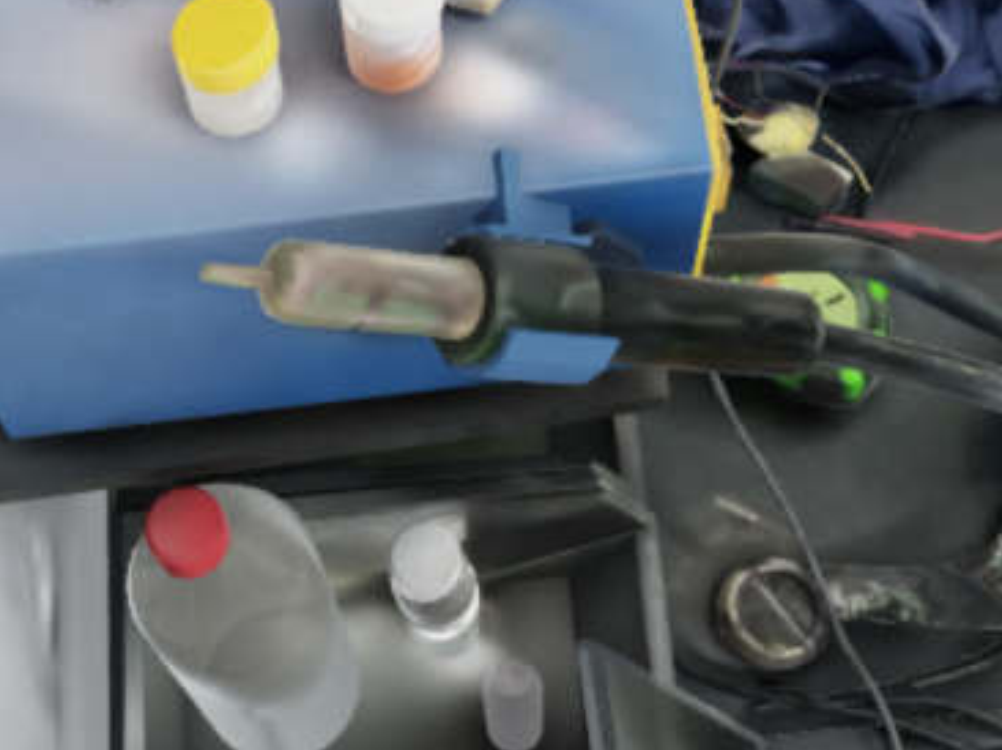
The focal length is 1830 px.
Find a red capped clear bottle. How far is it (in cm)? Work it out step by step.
Location: (269, 707)
Opposite edges: (178, 681), (324, 569)
Size in pixels = sqrt((324 - 178)^2 + (681 - 569)^2) = 184 px
Real size ≈ 7.5 cm
Depth = focal length * real size / size in pixels = 1830 * 7.5 / 184 = 74.6 cm
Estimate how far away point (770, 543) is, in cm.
89.2
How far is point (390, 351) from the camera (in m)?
0.633
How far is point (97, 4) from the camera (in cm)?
58.8
